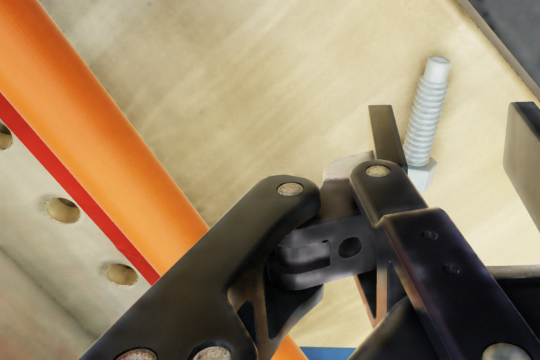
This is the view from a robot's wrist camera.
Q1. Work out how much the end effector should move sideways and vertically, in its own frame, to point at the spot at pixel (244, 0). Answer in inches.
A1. Left 2.5 in, then up 1.1 in

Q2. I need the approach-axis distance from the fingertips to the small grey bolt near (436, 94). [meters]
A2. Approx. 0.043 m

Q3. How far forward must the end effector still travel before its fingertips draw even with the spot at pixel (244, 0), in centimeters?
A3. Approx. 5.1 cm

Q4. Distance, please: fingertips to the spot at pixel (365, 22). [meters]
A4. Approx. 0.059 m

